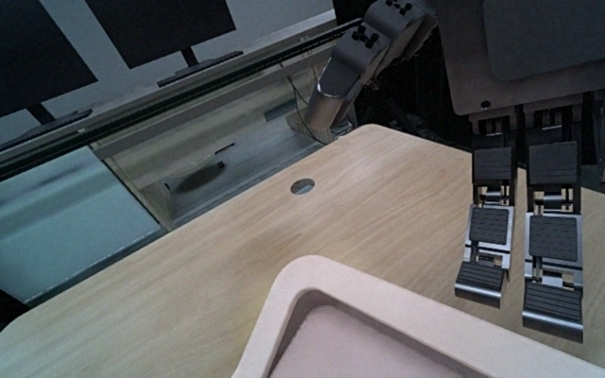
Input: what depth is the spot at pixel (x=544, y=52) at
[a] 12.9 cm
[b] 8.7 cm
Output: a
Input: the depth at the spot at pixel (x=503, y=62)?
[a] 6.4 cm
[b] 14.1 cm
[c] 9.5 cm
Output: b
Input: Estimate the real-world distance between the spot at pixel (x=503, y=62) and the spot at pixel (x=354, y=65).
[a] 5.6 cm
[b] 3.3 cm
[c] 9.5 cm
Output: c
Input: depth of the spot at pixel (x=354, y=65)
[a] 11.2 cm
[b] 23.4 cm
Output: a
